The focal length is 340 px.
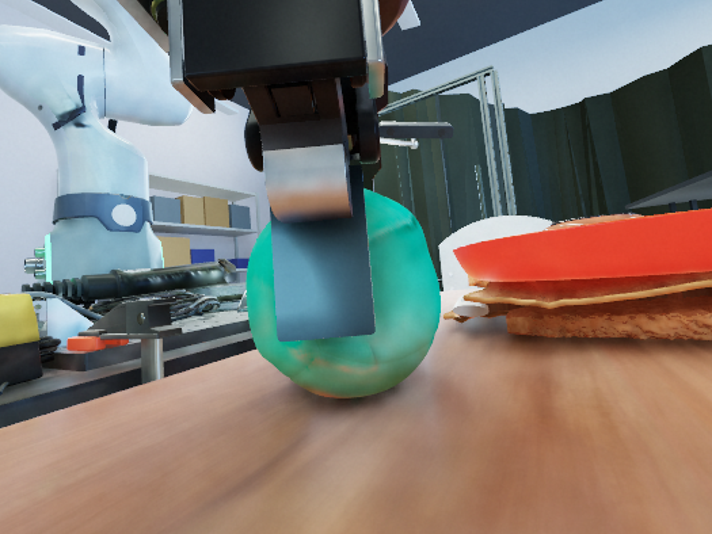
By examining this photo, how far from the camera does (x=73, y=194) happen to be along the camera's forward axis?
1.554ft

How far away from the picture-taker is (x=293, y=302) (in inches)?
2.88

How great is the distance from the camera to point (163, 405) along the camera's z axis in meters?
0.110

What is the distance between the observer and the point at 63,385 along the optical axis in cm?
21.3

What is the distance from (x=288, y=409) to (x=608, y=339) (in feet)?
0.432

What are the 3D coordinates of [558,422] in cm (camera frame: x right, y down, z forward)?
(4.4, 3.3, 7.3)

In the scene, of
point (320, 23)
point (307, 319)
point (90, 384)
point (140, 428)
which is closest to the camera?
point (320, 23)

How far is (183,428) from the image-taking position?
3.56 inches

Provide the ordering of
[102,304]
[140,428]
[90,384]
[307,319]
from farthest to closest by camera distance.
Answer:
1. [102,304]
2. [90,384]
3. [140,428]
4. [307,319]

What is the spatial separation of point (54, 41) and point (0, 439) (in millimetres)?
608

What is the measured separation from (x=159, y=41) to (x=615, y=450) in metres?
0.245

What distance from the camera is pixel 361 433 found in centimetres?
7.8

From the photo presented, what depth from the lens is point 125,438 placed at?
3.47 inches

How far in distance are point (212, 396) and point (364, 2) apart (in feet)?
0.379

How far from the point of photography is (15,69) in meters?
0.449

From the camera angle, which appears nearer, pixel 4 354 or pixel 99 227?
pixel 4 354

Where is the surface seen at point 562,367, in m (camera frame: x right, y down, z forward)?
(0.067, 0.032, 0.109)

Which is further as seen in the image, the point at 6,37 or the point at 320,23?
the point at 6,37

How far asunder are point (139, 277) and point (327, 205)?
0.500m

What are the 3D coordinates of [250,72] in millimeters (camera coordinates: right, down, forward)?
(-16, -29, 50)

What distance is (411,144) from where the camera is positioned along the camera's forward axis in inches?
30.70

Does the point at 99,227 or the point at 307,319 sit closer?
the point at 307,319

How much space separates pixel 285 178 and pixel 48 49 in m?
0.632
